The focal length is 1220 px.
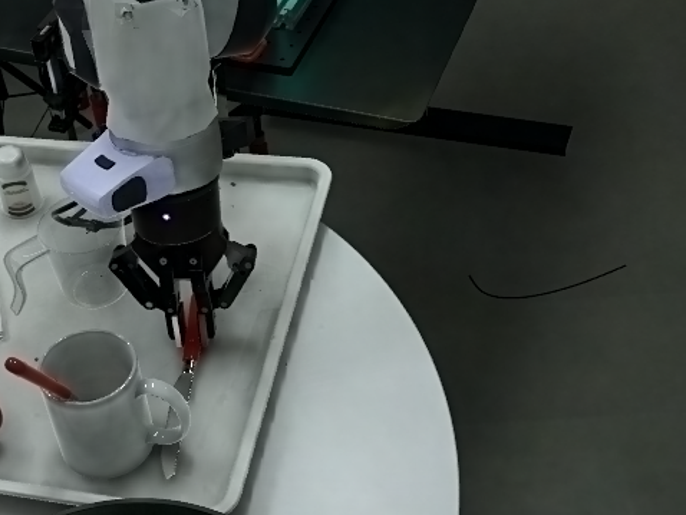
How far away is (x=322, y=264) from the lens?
3.854 ft

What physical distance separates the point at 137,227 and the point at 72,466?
20.7cm

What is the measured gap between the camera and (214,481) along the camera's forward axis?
3.237ft

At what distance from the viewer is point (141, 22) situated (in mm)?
883

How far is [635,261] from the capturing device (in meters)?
2.196

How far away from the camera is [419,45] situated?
1326 mm

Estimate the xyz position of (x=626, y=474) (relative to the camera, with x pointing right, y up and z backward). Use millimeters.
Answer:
(420, -325, -1869)

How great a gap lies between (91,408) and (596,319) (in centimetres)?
132.4

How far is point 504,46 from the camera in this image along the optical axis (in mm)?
2682

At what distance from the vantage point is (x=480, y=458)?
6.226ft

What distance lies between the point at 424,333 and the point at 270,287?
0.970 metres

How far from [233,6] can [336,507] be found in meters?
0.410

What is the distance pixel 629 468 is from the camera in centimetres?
187.7

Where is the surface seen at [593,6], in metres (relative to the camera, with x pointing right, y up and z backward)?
(0.536, 0.541, -2.773)

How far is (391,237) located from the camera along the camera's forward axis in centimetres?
226.7

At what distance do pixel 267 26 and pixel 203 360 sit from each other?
0.295m

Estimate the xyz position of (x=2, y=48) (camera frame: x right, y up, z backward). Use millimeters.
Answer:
(-382, 236, -1356)
